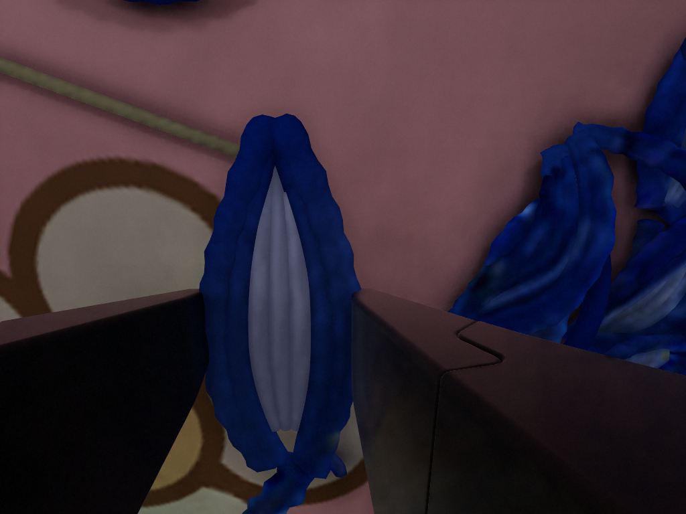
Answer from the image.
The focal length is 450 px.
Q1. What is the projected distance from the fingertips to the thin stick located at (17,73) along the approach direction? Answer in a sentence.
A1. In the gripper's forward direction, the gap from the tips to the thin stick located at (17,73) measures 0.042 meters.

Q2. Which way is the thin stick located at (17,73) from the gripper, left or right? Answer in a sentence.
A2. To grasp the thin stick located at (17,73), the jaws have to slide left.

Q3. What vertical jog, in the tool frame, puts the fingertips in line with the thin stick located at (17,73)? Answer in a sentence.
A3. In end-effector coordinates, the vertical delta from the gripper's pointing axis to the thin stick located at (17,73) is 0.041 meters up.

